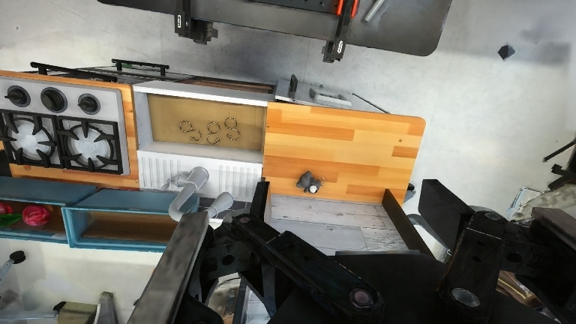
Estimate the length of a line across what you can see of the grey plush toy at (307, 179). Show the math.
Physical span ≈ 5.7 cm
Edges: (301, 175), (318, 188)
Apparent span = √((318 − 301)² + (188 − 175)²) = 21 px
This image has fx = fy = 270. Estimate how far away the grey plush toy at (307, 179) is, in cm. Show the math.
Distance = focal length × physical span / apparent span = 270 × 5.7 / 21 = 73.3 cm
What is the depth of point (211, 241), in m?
0.105
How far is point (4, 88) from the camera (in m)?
0.628
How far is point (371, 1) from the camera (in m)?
0.460
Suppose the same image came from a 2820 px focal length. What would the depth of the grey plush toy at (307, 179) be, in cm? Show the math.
Distance = focal length × physical span / apparent span = 2820 × 5.7 / 21 = 765.4 cm
